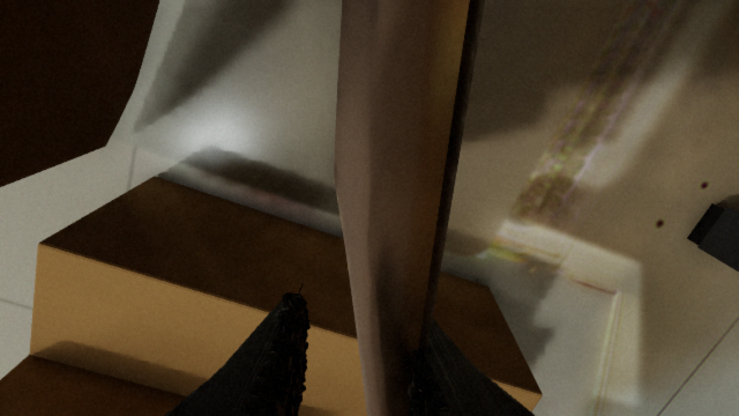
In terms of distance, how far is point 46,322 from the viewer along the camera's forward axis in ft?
0.827

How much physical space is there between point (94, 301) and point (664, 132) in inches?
17.62

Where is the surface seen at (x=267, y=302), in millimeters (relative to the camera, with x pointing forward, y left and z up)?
(257, 65, -60)

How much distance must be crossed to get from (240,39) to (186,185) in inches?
5.36

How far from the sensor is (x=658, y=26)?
0.314 metres

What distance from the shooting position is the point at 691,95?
333mm

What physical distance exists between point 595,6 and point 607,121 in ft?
0.303

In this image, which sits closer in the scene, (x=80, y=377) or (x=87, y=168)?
(x=80, y=377)

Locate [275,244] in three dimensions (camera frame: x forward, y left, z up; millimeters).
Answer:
(325, 76, -29)

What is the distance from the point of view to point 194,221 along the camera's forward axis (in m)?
0.313

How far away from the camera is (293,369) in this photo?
0.083 metres

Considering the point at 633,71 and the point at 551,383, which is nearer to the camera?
the point at 633,71

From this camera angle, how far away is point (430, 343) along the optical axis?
71 millimetres

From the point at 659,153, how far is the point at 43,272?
0.467m

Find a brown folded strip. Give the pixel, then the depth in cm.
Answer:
(397, 112), 7.8 cm

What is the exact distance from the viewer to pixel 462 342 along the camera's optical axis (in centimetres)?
29.4

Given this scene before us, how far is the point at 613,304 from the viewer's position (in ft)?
1.336

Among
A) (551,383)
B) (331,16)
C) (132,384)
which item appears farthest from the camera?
(551,383)
